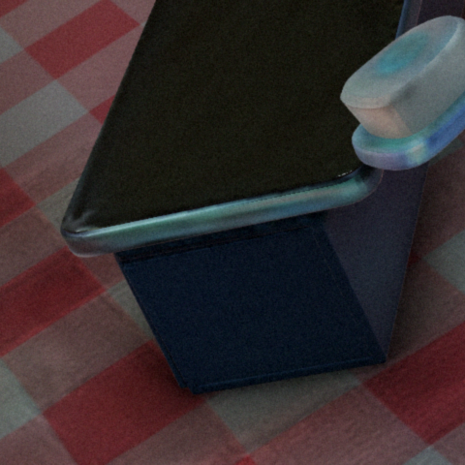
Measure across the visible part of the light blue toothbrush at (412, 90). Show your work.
Real size ≈ 1.9 cm
Opposite edges: (381, 50), (452, 140)
Apparent size = √((452 - 381)² + (140 - 50)²) = 115 px
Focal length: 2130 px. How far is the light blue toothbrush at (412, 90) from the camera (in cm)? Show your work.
Distance = focal length × real size / apparent size = 2130 × 1.9 / 115 = 35.2 cm
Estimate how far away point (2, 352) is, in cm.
54.3
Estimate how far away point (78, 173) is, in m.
0.599
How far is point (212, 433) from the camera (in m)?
0.481
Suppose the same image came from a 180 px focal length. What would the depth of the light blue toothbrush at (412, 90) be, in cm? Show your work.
Distance = focal length × real size / apparent size = 180 × 1.9 / 115 = 3.0 cm
